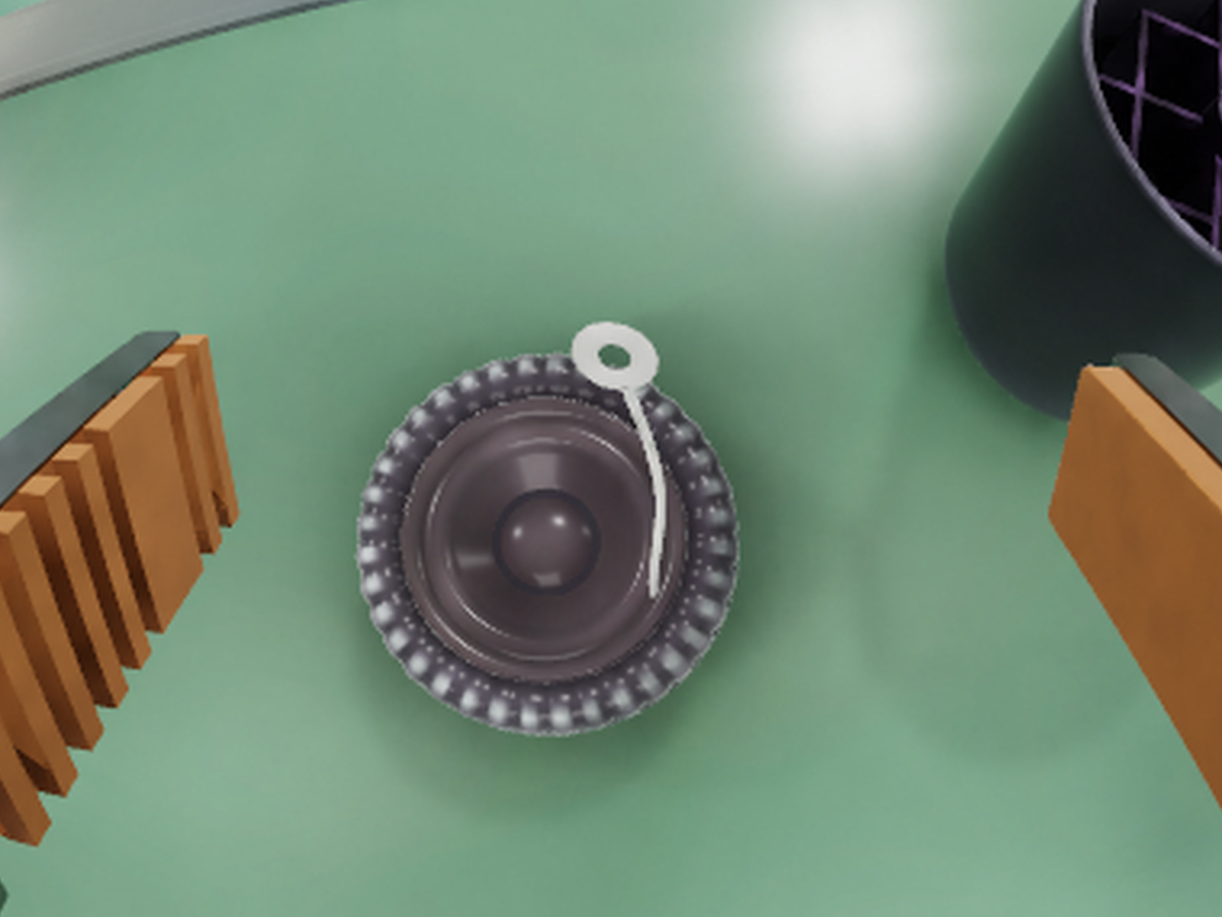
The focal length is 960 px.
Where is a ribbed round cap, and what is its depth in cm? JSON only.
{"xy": [590, 493], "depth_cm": 15.1}
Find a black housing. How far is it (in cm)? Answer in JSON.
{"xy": [1117, 175], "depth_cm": 10.9}
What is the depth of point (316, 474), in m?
0.17
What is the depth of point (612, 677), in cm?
13.8
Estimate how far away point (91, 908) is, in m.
0.15
